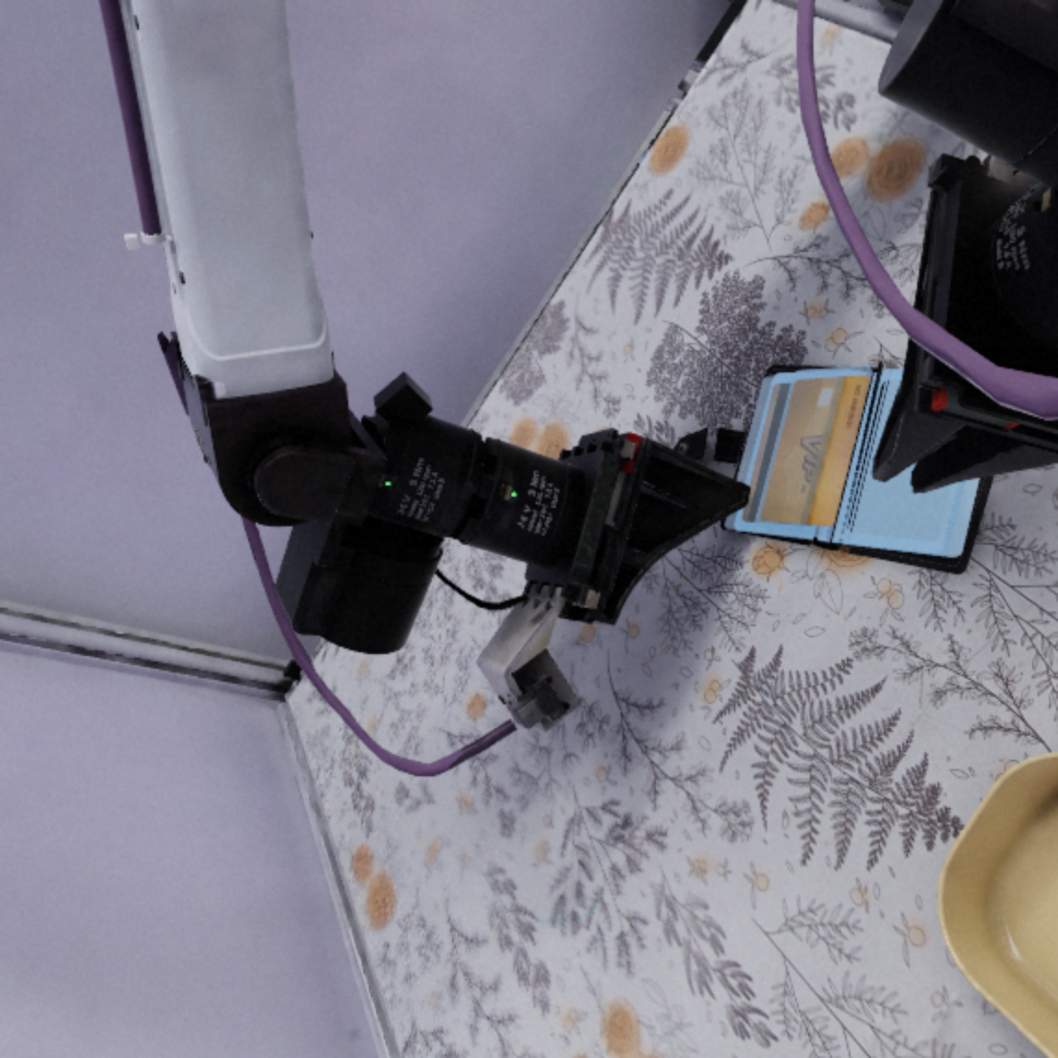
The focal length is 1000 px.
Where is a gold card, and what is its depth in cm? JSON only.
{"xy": [838, 443], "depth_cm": 54.4}
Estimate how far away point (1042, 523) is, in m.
0.47
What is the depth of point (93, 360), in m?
0.75
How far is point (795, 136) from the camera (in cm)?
65.9
